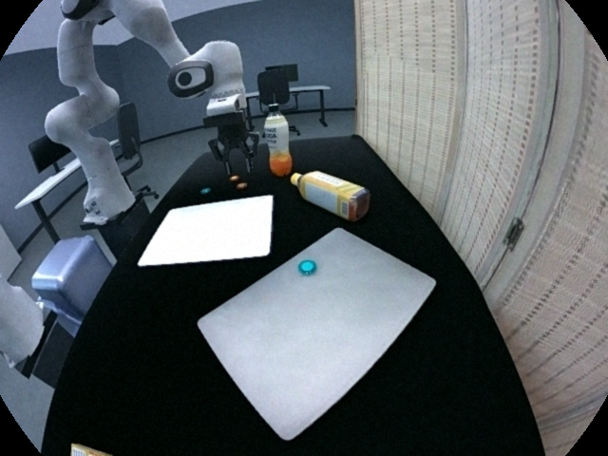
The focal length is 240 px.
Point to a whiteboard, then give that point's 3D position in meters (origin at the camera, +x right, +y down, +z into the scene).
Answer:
[223, 221], at (-0.180, -0.014, 0.516)

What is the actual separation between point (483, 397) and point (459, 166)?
23.37 inches

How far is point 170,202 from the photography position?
0.629m

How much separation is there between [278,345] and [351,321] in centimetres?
9.7

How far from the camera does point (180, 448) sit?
0.164 meters

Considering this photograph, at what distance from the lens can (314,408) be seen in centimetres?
20.5

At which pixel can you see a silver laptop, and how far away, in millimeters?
[370,299], 314 millimeters

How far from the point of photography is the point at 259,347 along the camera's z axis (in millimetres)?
272

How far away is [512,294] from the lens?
0.266 m

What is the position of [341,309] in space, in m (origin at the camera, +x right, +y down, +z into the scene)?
(0.051, 0.110, 0.307)

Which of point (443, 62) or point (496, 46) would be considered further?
point (443, 62)

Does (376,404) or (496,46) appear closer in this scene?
(376,404)

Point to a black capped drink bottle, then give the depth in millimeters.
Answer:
(275,144), 624 millimeters

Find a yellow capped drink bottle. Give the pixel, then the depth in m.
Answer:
(319, 185), 0.501 m

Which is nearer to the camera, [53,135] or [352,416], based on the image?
[352,416]

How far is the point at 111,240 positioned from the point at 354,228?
2.473 ft

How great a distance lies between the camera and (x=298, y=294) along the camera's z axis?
33.5cm

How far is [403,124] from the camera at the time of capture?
30.09 inches

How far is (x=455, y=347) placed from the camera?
0.813ft

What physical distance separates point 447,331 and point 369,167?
0.547 meters

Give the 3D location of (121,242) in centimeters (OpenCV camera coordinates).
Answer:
(-59.4, 4.8, 61.8)
